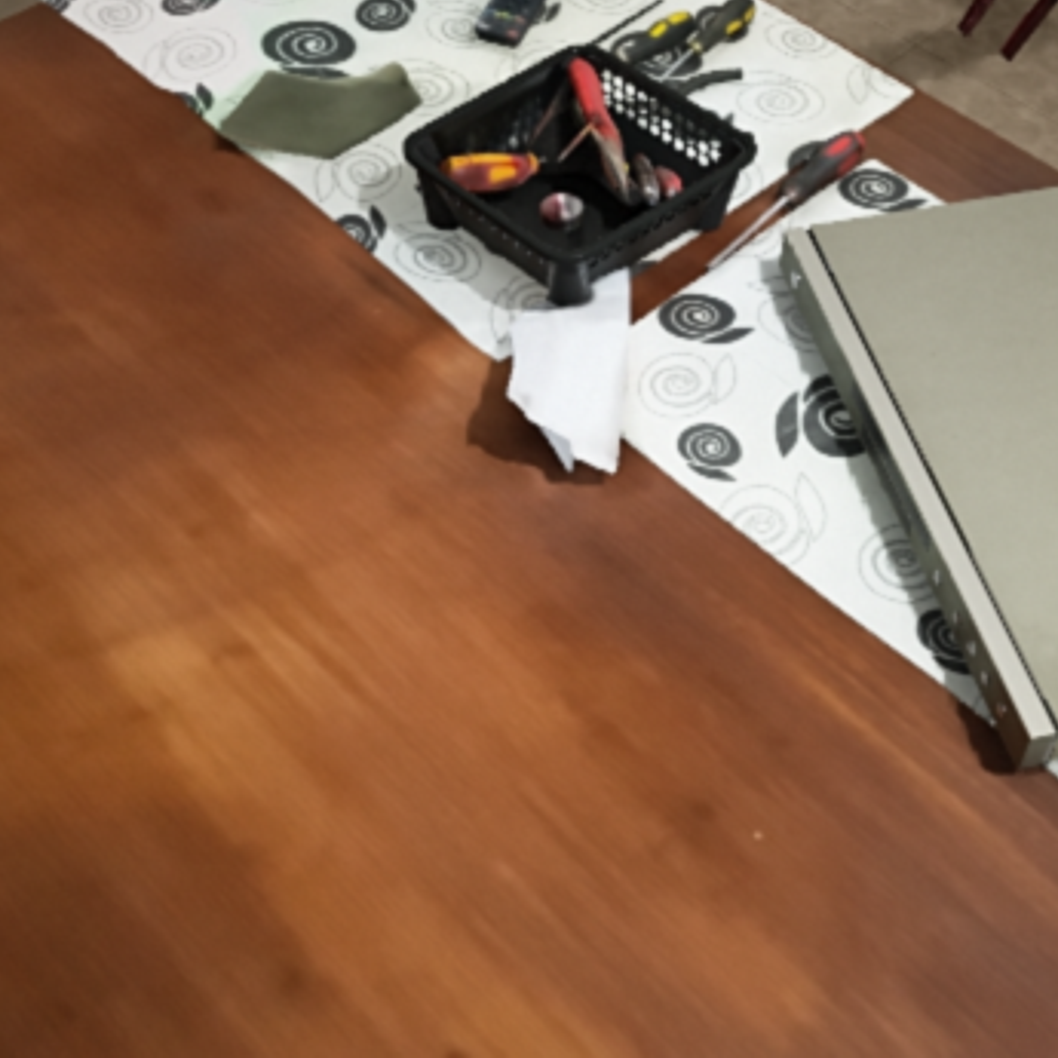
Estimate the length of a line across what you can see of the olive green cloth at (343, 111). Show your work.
Actual size ~ 15.5 cm
Endpoints: (221, 120), (419, 106)
Apparent size = sqrt((419 - 221)**2 + (120 - 106)**2) = 198 px
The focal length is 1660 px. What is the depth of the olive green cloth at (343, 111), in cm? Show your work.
Depth = focal length * actual size / apparent size = 1660 * 15.5 / 198 = 129.9 cm
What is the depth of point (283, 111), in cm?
130.6
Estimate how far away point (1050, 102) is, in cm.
263.8
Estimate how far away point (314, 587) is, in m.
1.020
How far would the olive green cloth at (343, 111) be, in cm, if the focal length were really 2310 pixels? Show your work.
Depth = focal length * actual size / apparent size = 2310 * 15.5 / 198 = 180.8 cm
